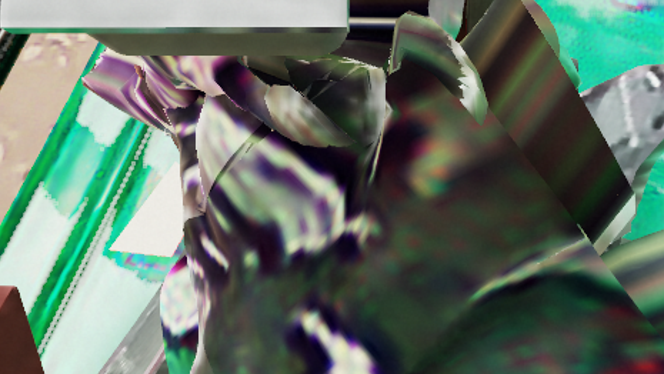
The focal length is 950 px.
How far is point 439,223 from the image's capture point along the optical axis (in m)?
0.101

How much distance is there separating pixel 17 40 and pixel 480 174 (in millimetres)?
343

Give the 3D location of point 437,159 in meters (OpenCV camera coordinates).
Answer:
(0.011, -0.003, 0.099)

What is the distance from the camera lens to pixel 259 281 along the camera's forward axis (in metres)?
0.107

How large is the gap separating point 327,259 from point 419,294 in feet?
0.035

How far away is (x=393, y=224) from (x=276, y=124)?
0.67 inches

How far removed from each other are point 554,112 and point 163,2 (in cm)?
6.4

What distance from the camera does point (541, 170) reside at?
12.2cm

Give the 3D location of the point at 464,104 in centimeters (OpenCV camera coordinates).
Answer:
(1.4, -0.9, 10.2)

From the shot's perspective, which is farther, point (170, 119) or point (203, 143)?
point (170, 119)

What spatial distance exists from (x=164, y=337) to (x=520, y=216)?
0.072 metres

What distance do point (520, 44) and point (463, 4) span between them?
0.041 ft

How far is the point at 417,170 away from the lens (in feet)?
0.326

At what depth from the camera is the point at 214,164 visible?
0.111 metres

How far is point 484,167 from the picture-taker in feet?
0.335

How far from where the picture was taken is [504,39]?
0.407 feet

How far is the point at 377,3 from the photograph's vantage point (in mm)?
128

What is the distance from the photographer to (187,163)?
0.415 feet

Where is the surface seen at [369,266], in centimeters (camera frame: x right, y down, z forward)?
(0.4, 0.8, 10.1)
